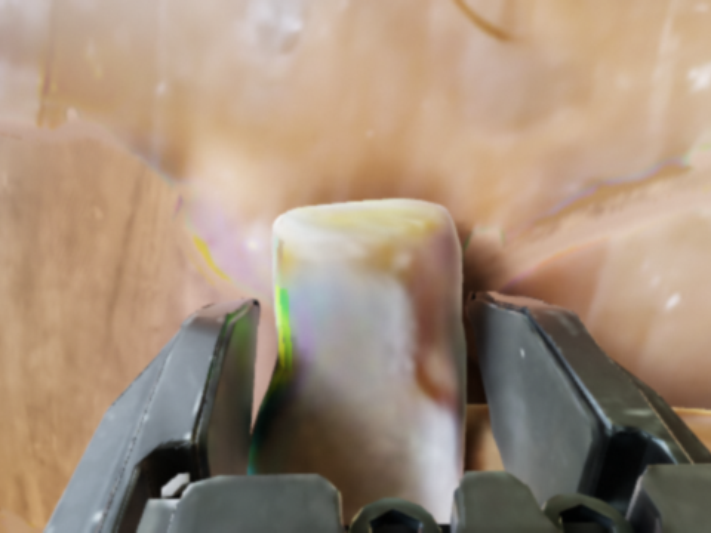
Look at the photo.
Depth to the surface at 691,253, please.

108 mm

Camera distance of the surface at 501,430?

89 mm

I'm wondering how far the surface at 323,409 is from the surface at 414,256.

29 mm

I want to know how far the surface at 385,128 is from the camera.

111 mm

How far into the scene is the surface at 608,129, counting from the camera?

104 mm

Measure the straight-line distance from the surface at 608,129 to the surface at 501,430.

60 mm

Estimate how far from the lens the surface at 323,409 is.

87 mm

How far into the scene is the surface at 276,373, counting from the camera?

93 mm

